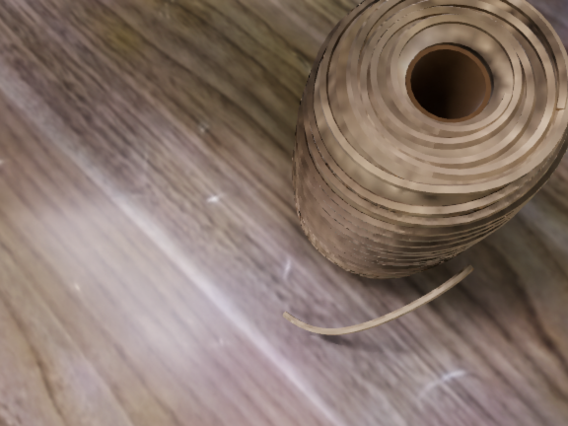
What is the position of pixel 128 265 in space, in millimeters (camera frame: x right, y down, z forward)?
(-59, 20, 237)

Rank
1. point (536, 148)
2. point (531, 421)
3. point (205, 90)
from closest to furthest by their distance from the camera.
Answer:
point (536, 148)
point (531, 421)
point (205, 90)

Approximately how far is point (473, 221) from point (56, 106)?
186 mm

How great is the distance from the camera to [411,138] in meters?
0.139

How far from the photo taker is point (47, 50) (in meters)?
0.264

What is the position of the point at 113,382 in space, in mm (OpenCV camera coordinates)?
(-62, 62, 226)

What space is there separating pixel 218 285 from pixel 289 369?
4.1cm

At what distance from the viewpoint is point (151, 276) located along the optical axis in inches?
9.28

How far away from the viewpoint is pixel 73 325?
9.17 inches

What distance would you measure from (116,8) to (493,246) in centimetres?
18.6

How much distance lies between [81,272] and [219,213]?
0.187ft

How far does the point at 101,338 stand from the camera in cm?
23.1

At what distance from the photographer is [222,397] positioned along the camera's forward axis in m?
0.222

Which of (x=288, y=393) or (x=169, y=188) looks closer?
(x=288, y=393)

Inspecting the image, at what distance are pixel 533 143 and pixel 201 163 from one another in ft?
0.467

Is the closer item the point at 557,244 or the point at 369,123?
the point at 369,123

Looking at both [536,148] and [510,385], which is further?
[510,385]

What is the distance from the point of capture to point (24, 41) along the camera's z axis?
26.6 cm

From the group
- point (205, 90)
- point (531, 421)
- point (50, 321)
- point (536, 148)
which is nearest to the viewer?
point (536, 148)

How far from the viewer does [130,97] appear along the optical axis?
0.840 ft

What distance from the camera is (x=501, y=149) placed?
136 millimetres

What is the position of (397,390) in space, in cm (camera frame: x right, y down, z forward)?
(4.1, 6.4, 21.9)

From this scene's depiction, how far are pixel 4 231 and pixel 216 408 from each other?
10.8 cm
